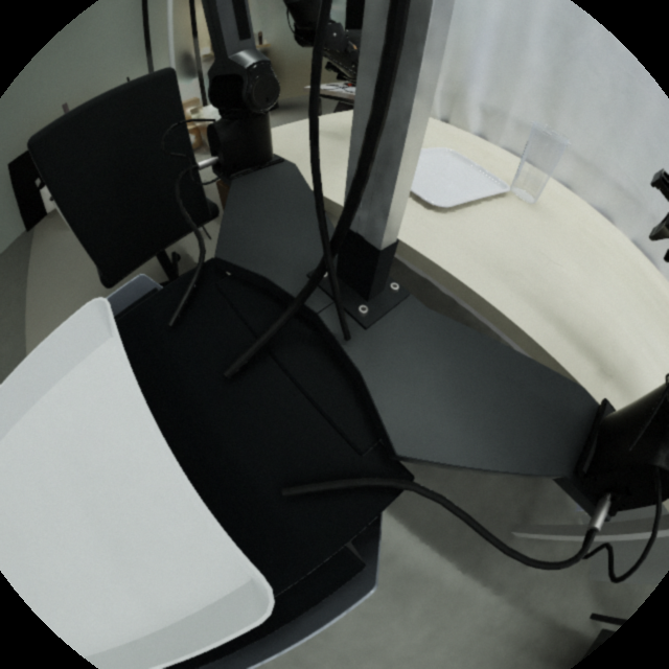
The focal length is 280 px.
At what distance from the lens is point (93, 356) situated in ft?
0.701

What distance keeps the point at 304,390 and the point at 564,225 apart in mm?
612

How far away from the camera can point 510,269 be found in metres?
0.329

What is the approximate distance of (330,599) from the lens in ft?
0.534

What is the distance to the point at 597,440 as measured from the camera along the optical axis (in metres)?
0.162

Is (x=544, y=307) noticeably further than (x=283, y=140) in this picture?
No

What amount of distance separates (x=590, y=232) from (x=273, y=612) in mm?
829

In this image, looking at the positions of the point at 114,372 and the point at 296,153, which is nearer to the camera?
the point at 114,372

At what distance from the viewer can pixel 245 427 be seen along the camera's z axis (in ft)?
0.660

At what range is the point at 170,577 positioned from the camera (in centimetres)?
12.8

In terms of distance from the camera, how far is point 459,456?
177 millimetres

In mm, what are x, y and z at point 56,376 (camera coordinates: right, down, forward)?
(-292, 45, 192)

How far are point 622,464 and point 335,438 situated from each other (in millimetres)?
230

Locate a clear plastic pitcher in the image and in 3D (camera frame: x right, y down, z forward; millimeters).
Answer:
[528, 172], at (380, -316, 397)

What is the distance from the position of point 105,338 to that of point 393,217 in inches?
11.38

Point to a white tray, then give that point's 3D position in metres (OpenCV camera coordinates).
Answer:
(473, 182), at (0.272, -0.299, 0.453)

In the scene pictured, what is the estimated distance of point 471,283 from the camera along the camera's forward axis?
30.8 cm

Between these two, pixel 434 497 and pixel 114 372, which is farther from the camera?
pixel 114 372

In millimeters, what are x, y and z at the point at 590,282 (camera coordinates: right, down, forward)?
(434, -88, 335)
